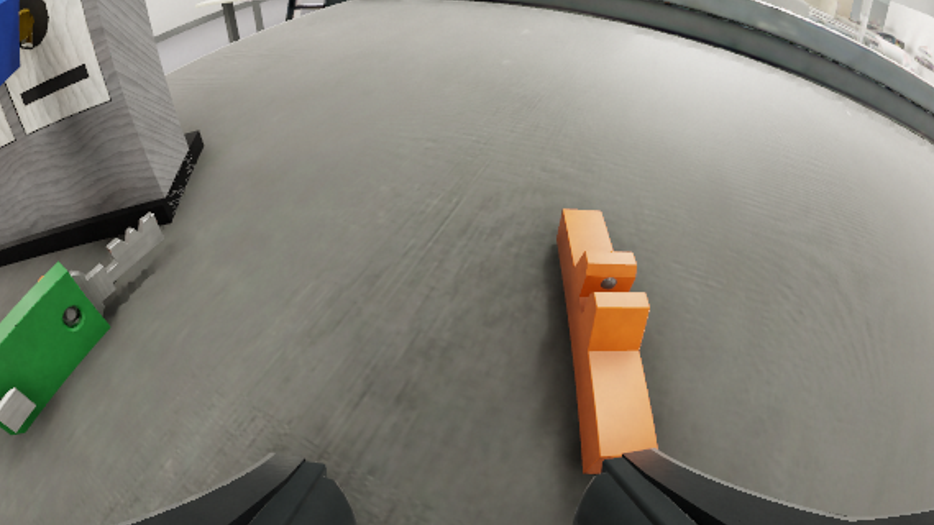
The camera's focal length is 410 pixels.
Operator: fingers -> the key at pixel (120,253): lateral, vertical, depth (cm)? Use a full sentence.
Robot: From the current fingertip position, the key at pixel (120,253) is reached by moving 13.8 centimetres left, 5.1 centimetres up and 6.5 centimetres forward.
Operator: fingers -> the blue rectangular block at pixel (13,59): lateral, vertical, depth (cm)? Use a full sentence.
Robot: From the current fingertip position, the blue rectangular block at pixel (13,59) is reached by moving 18.1 centimetres left, 12.4 centimetres up and 1.3 centimetres forward.
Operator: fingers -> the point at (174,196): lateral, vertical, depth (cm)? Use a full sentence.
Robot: From the current fingertip position, the point at (174,196) is reached by moving 14.9 centimetres left, 8.5 centimetres up and 11.5 centimetres forward.
